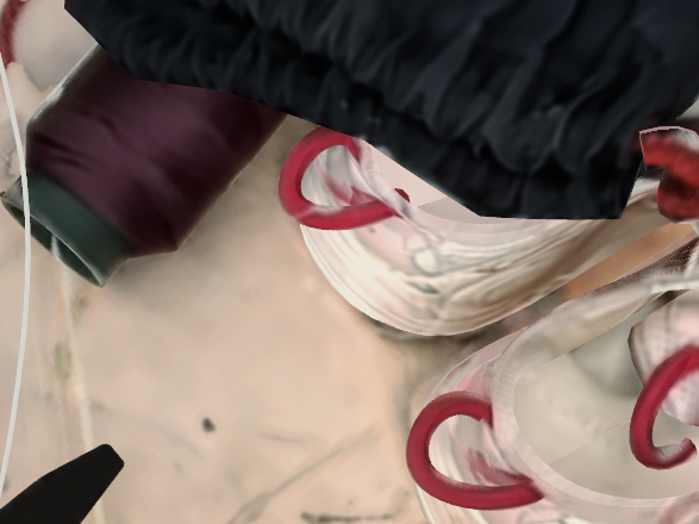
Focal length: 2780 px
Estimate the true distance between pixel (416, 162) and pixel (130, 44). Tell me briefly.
Looks like 74 mm.

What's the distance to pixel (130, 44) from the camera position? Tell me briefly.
Close to 626 mm.

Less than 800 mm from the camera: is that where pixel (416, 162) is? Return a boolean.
true

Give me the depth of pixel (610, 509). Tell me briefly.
Roughly 603 mm.

